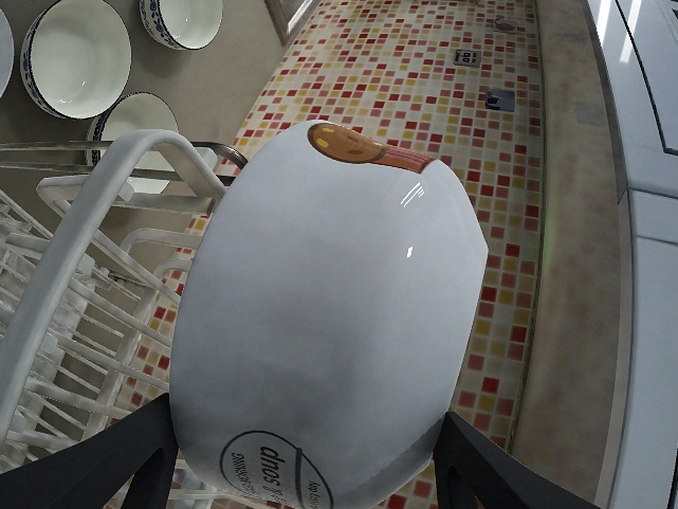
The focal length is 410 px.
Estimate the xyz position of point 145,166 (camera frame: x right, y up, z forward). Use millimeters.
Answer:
(-295, 133, 573)

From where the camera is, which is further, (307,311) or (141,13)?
(141,13)

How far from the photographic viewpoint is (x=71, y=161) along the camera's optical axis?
0.46 m

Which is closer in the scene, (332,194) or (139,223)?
(332,194)

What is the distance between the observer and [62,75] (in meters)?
0.41

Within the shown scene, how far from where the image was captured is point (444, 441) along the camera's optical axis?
0.10 meters

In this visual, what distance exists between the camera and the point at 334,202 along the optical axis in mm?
95

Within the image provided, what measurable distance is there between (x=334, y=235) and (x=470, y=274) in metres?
0.04

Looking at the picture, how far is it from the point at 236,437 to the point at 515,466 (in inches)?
2.44

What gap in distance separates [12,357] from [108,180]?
0.176 ft

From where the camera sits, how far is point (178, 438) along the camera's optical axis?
9.3cm

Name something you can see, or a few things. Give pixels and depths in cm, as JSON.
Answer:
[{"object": "white bowl", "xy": [370, 237], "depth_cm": 8.8}]

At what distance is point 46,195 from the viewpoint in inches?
5.05

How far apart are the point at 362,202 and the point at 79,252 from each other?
0.07m

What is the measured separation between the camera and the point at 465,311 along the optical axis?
99 millimetres

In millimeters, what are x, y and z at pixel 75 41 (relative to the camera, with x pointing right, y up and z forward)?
(-339, 273, 408)

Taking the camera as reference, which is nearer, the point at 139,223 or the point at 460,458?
the point at 460,458

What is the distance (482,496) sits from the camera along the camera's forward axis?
0.229 feet
